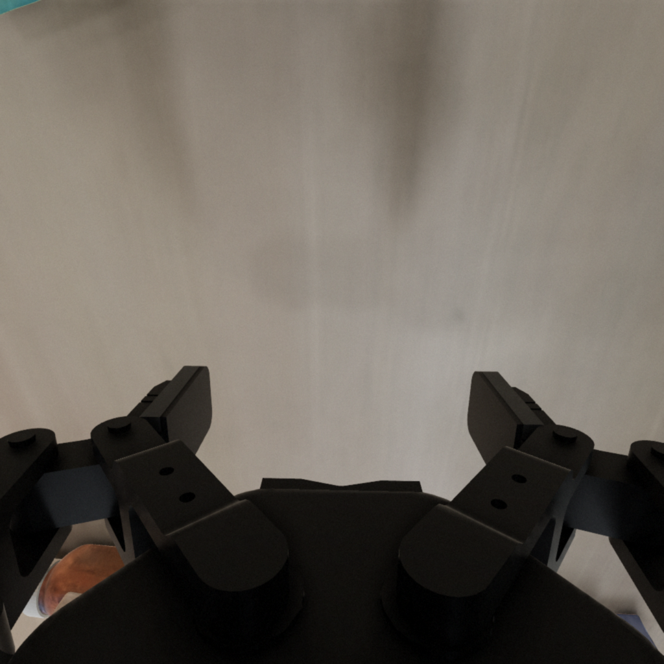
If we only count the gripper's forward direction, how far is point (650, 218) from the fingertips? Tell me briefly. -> About 6.1 centimetres along the axis.
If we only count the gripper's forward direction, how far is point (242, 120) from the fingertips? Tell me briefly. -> About 6.5 centimetres along the axis.
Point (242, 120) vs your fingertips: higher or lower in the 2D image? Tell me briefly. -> In the 2D image, point (242, 120) appears higher than the fingertips.
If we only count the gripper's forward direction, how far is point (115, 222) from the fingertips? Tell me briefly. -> About 8.0 centimetres along the axis.
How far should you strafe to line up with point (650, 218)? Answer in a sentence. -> It comes to 13.4 centimetres right.
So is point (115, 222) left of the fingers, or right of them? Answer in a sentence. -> I'm going with left.
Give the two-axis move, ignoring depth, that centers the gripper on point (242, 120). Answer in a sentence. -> Shift it 4.1 centimetres left and 9.2 centimetres up.
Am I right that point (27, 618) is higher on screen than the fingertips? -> No.
